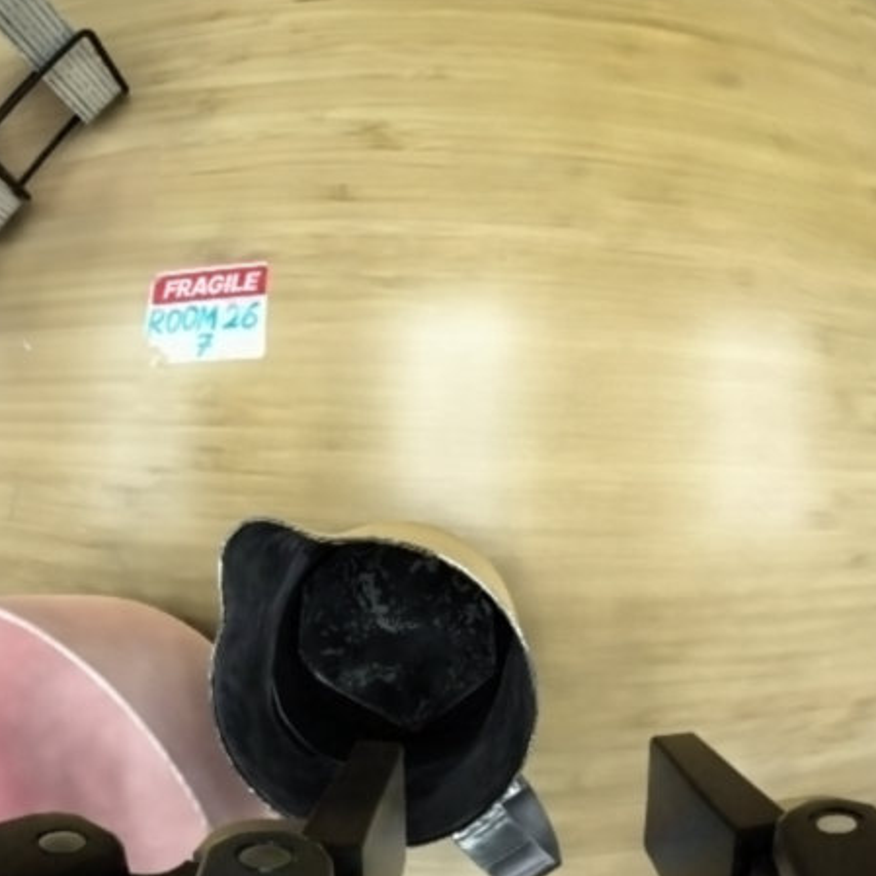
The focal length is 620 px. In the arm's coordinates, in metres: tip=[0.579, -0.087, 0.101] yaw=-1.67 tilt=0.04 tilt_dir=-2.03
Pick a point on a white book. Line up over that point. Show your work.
White book: at (30, 16)
Where the gripper would land: (487, 660)
Offset right in the picture: about -0.171 m
Offset up in the picture: about 0.222 m
Picture right, in the arm's axes = (cos(yaw), sin(yaw)) = (cos(-1.67), sin(-1.67)) = (-0.099, -0.995)
Picture up, in the arm's axes = (-sin(yaw), cos(yaw)) = (0.995, -0.099)
Move = offset right * picture right + offset up * picture up = -0.171 * (-0.099, -0.995) + 0.222 * (0.995, -0.099) = (0.238, 0.148) m
New position = tip + move = (0.579, -0.087) + (0.238, 0.148) = (0.817, 0.061) m
Length of the move = sqrt(0.238^2 + 0.148^2) = 0.280 m
Lined up to begin with (within 0.02 m)? 0.280 >= 0.02, so no
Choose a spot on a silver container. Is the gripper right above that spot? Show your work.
Silver container: at (326, 662)
Where the gripper would land: (487, 660)
Offset right in the picture: about -0.052 m
Offset up in the picture: about -0.001 m
Picture right, in the arm's axes = (cos(yaw), sin(yaw)) = (cos(-1.67), sin(-1.67)) = (-0.099, -0.995)
Picture up, in the arm's axes = (-sin(yaw), cos(yaw)) = (0.995, -0.099)
Move = offset right * picture right + offset up * picture up = -0.052 * (-0.099, -0.995) + (-0.001) * (0.995, -0.099) = (0.004, 0.052) m
New position = tip + move = (0.579, -0.087) + (0.004, 0.052) = (0.583, -0.035) m
Length of the move = sqrt(0.004^2 + 0.052^2) = 0.052 m
Lined up (within 0.02 m)? 0.052 >= 0.02, so no
